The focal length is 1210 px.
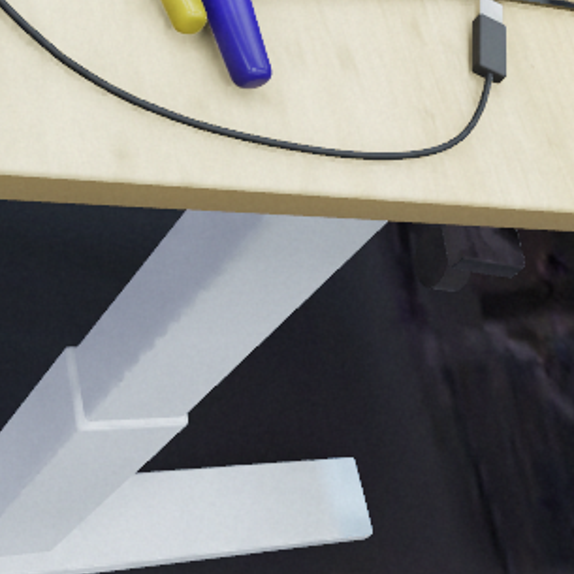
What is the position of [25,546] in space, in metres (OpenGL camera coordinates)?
(-0.215, -0.214, -1.020)

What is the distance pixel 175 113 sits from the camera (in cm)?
41.1

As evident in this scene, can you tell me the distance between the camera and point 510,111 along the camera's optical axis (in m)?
0.50

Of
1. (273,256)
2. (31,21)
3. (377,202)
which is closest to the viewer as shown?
(31,21)

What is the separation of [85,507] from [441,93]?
574 mm

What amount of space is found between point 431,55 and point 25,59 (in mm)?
177

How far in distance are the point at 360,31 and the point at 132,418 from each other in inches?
15.73

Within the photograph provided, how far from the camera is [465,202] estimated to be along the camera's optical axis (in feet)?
1.52

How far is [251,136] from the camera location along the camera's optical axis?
42.2cm

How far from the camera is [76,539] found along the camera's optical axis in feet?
3.51

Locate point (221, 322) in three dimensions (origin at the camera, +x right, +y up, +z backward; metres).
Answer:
(-0.037, -0.020, -0.696)

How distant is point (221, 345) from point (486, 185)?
28.9 centimetres

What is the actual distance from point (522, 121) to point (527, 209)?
0.04m

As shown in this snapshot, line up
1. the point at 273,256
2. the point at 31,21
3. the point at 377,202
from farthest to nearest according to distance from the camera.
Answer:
the point at 273,256
the point at 377,202
the point at 31,21

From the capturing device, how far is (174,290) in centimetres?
68.2

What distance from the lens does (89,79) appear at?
1.318ft

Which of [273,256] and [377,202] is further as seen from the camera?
[273,256]

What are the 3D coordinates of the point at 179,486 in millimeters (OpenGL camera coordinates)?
(-99, -185, -1139)

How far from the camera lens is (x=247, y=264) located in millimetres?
633

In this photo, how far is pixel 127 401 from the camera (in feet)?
2.55

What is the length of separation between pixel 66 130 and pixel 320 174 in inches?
3.70
